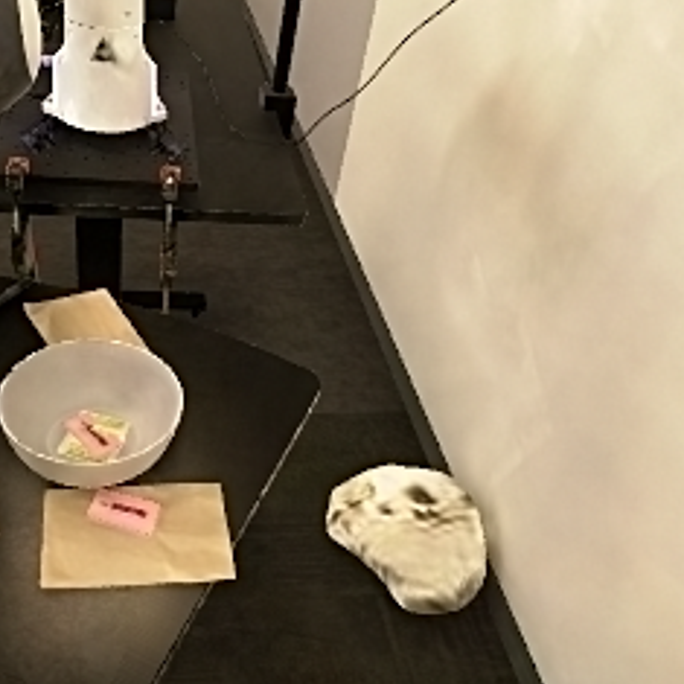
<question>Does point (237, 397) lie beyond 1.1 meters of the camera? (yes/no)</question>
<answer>no</answer>
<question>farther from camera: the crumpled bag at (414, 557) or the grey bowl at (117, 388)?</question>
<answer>Looks like the crumpled bag.</answer>
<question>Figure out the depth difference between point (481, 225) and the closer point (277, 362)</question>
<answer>Depth difference is 1.01 meters.</answer>
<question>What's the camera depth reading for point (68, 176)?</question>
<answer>Roughly 1.01 meters.</answer>
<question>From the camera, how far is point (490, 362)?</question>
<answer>Depth: 1.82 meters.</answer>
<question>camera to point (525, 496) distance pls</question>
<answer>Roughly 1.67 meters from the viewpoint.</answer>
